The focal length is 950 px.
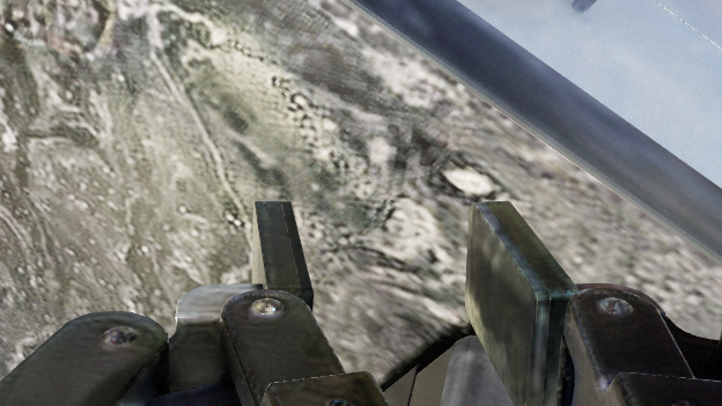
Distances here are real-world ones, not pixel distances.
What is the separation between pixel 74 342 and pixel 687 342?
8.1 cm

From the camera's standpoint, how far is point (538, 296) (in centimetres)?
13.7

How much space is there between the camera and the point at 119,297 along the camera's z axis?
39.1 cm

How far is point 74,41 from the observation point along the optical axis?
31.6cm

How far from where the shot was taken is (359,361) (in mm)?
380

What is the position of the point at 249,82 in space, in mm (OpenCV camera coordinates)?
(-37, -40, 311)

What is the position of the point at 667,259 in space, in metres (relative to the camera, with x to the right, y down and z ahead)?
(0.097, 0.018, 0.318)

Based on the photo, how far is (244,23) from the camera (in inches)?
11.73

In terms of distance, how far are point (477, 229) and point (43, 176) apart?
0.24 meters

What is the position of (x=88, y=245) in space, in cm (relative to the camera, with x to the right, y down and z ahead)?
(-11.0, 1.7, 37.7)

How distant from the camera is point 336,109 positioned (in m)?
0.31

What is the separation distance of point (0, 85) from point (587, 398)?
27.8 cm

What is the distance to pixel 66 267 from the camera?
0.39 meters

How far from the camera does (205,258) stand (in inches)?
14.39

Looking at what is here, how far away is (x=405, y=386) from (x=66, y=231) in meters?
0.15

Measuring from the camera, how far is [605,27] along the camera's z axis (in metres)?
0.42

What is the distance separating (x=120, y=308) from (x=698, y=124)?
0.821ft
